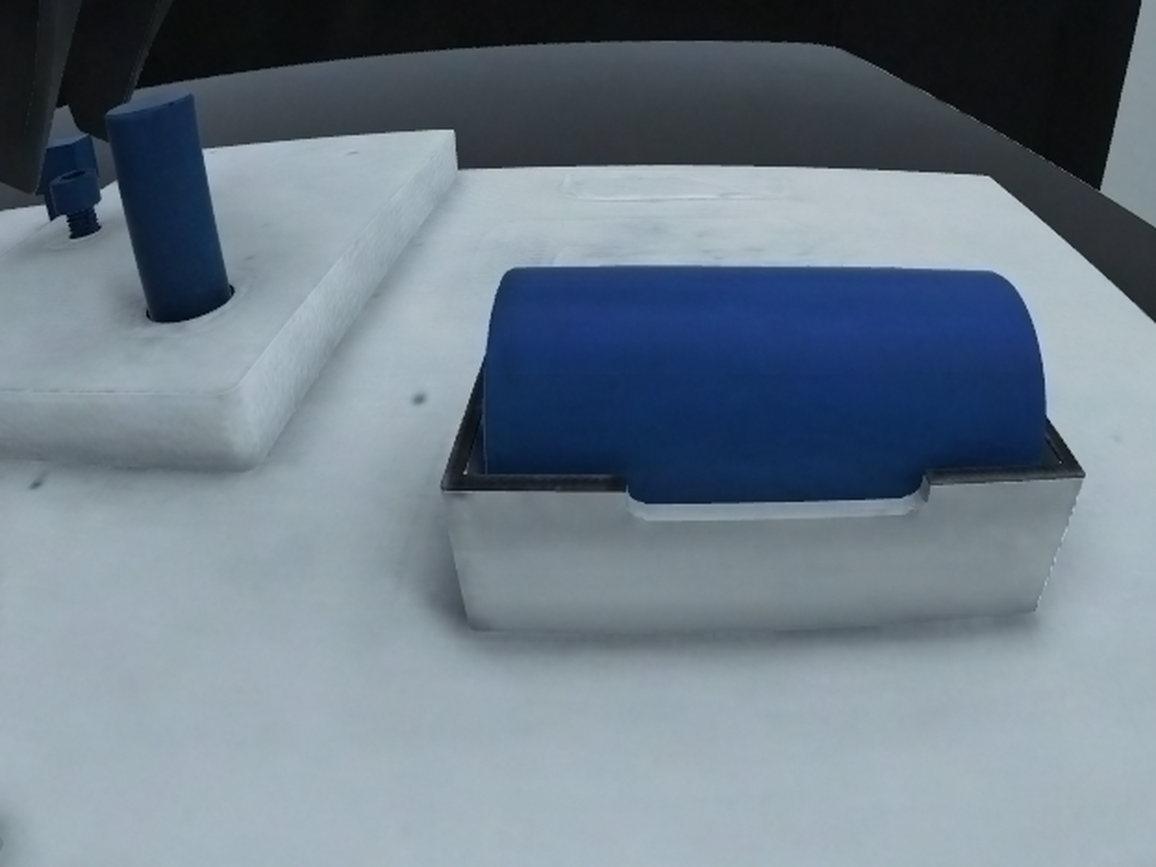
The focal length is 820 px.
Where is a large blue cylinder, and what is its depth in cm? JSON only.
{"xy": [680, 423], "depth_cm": 7.9}
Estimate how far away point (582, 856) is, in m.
0.063
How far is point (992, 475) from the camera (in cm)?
7.9
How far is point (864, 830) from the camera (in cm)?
6.5
